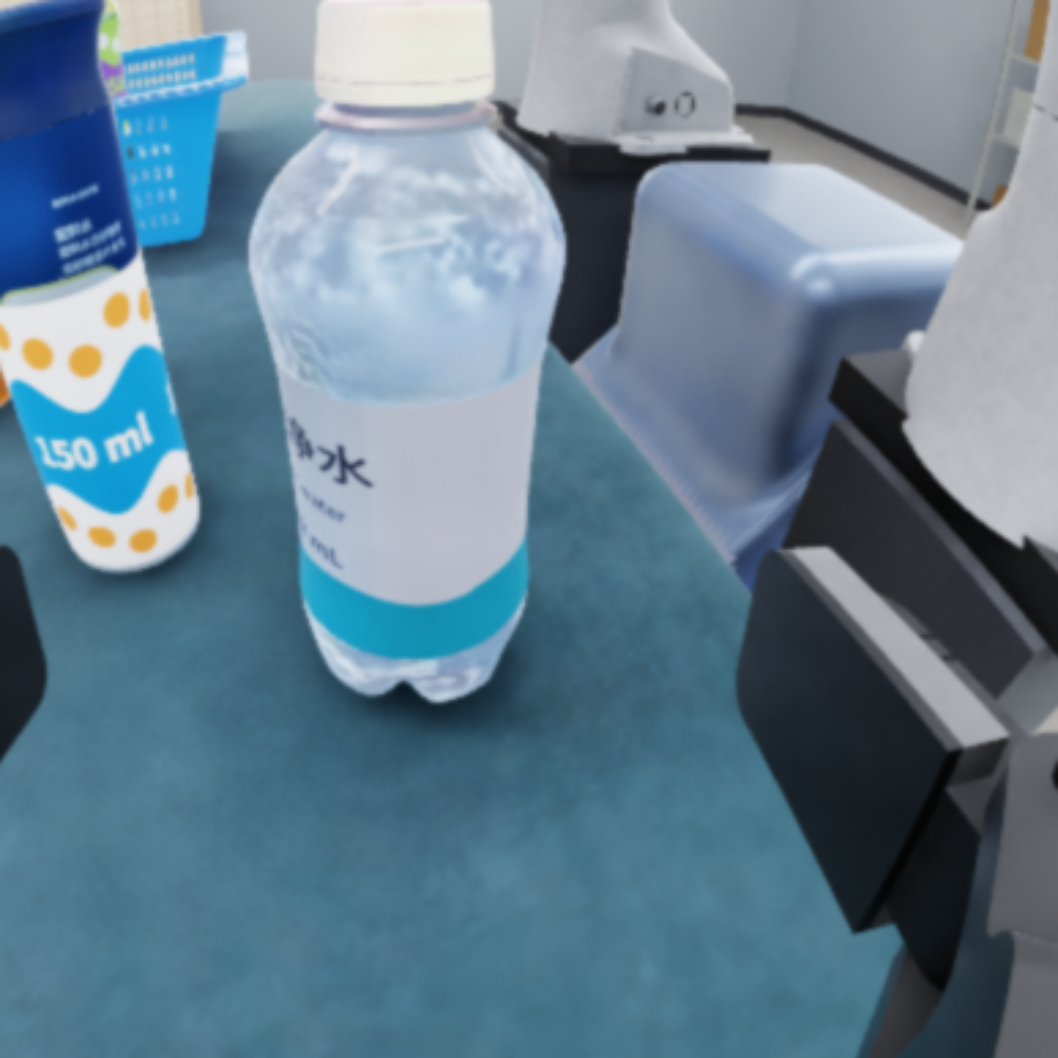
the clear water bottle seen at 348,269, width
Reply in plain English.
5.0 cm or so.
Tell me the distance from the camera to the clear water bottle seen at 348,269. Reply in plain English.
The clear water bottle seen at 348,269 sits about 11.3 cm away.
